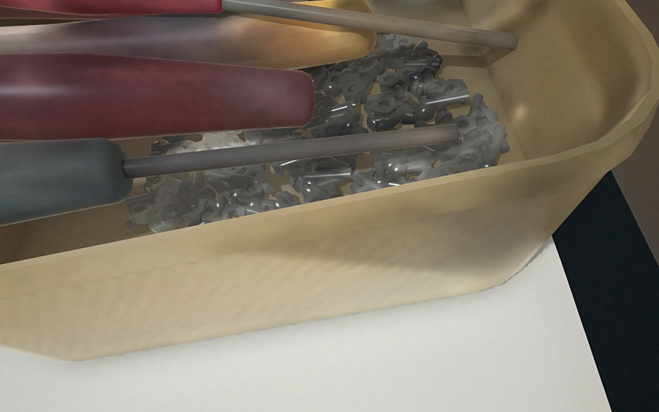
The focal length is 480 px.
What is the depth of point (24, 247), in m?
0.155
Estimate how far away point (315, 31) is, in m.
0.151
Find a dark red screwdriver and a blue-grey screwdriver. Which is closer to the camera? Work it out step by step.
Dark red screwdriver: at (154, 96), depth ≈ 12.9 cm
Blue-grey screwdriver: at (41, 192), depth ≈ 10.6 cm
Compare the depths: 10.6 < 12.9
Closer: blue-grey screwdriver
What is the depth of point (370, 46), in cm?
15.5
